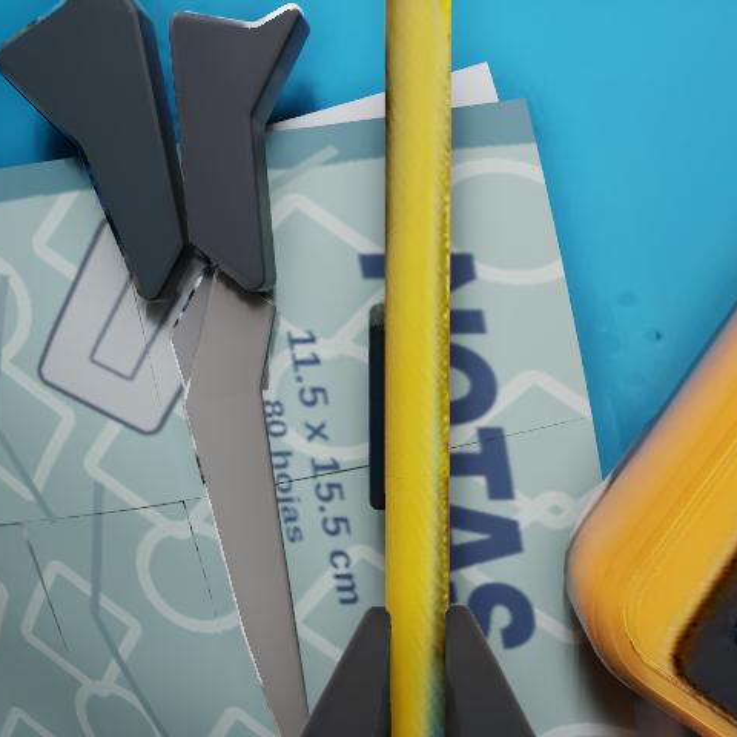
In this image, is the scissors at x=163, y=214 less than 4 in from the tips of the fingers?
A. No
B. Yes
B
